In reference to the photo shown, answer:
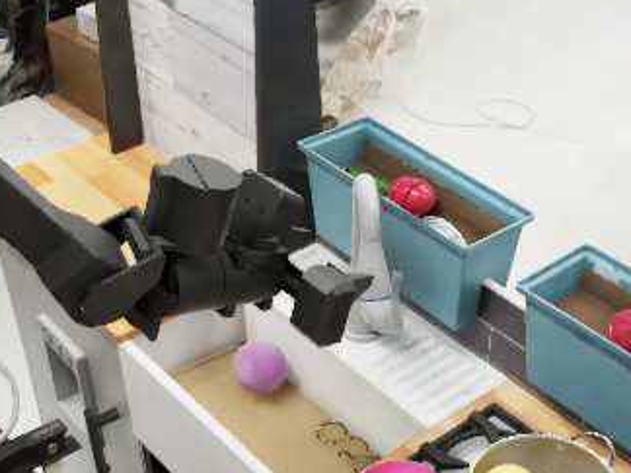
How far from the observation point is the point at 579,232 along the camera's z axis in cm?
237.3

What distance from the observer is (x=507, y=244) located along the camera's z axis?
3.617 feet

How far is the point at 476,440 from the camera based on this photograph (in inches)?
41.15

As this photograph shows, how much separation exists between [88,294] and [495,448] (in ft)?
1.21

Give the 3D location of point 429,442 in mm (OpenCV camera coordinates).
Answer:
(113, 205, 1065)

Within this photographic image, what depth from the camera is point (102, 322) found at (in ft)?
2.78

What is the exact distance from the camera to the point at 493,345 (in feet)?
3.73

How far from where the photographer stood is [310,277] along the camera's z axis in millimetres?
908

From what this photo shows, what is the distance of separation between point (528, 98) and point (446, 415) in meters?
1.92

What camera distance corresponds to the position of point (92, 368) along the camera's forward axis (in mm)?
1357

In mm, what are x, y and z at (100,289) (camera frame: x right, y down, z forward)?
(-161, 40, 830)

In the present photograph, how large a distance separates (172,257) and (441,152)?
6.107 ft

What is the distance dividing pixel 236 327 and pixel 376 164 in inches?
10.48

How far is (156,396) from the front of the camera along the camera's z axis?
1193 mm

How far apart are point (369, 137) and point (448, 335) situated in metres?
0.25

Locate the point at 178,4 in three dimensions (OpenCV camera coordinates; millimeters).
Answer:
(-162, -274, 1342)

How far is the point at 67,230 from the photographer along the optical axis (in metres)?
0.82
